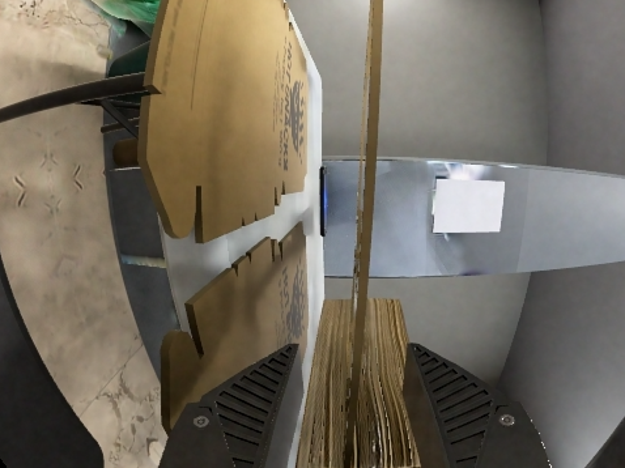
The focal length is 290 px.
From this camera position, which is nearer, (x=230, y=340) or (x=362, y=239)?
(x=362, y=239)

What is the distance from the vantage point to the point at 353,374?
5.65 inches

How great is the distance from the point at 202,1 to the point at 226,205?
11.0cm

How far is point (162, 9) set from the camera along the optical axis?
0.080 m

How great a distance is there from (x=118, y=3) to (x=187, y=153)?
2.922 feet

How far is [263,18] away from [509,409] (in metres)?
0.273

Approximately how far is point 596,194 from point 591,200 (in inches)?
1.36

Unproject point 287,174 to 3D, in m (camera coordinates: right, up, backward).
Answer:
(-0.028, 0.064, -0.316)

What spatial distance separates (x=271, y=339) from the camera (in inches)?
9.90

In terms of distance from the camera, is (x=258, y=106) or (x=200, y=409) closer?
(x=200, y=409)

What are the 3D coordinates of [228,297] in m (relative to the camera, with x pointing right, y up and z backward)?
(-0.049, -0.037, -0.164)

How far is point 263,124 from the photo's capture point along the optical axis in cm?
22.2

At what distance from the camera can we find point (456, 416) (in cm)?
6.6

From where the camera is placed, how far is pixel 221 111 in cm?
14.5

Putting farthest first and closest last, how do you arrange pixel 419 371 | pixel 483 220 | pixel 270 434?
pixel 483 220 → pixel 419 371 → pixel 270 434

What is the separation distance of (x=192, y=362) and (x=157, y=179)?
8.0 cm

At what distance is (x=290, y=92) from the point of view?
31.0 cm

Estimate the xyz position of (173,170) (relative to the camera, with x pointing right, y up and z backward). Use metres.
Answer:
(-0.056, 0.024, -0.107)

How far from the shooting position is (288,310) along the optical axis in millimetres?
326

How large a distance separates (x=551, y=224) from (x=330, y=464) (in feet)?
2.889

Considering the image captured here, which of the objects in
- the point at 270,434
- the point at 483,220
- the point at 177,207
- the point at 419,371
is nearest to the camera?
the point at 270,434

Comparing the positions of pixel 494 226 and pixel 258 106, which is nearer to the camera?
pixel 258 106

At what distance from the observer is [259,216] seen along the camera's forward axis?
0.737 ft
